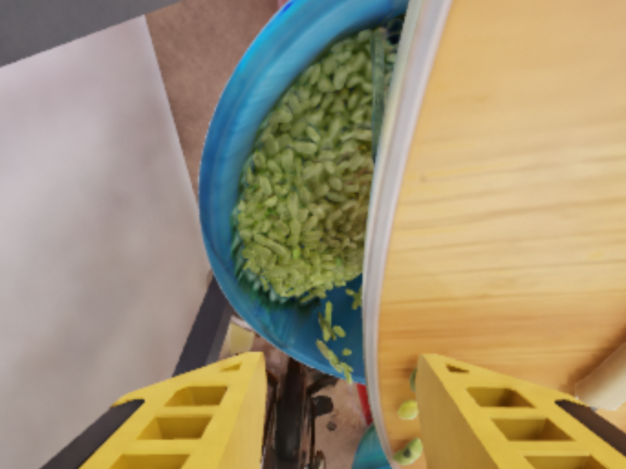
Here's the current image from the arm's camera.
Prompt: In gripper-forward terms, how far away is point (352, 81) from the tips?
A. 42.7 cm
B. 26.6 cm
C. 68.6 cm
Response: B

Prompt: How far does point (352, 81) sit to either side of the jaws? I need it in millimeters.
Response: right 20 mm

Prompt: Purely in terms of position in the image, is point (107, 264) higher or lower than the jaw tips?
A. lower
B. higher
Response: B

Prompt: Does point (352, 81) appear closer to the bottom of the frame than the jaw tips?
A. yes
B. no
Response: B

